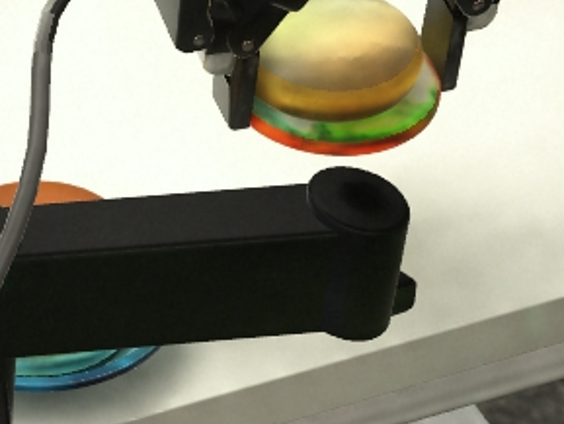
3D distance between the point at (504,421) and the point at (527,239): 107 cm.
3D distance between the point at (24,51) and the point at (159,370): 18 cm.
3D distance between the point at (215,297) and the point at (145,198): 3 cm.
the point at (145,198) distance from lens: 88 cm.
